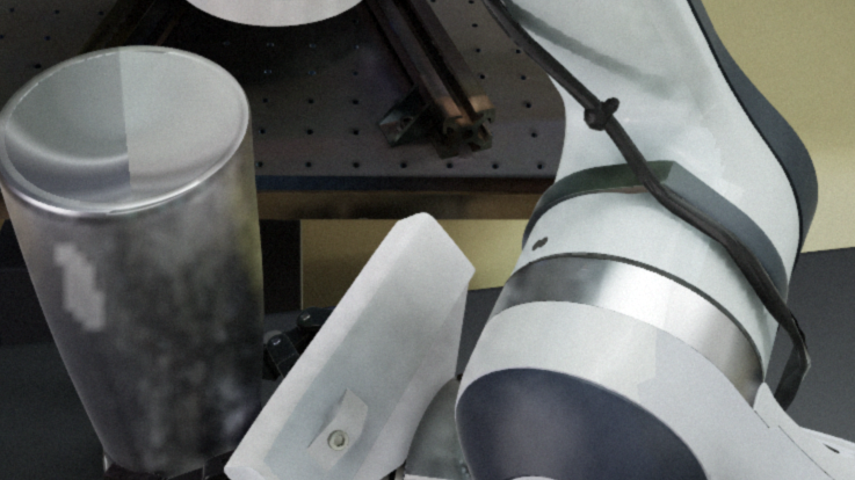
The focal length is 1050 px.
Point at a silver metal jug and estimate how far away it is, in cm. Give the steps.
Pixel: (88, 150)
Edges: (37, 295), (258, 222)
Apparent size = √((258 − 37)² + (295 − 222)²) = 233 px
True size ≈ 8.8 cm
Distance = focal length × true size ÷ apparent size = 1050 × 8.8 ÷ 233 = 39.7 cm
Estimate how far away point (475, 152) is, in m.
0.709
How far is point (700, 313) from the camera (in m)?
0.332
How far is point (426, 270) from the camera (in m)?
0.440
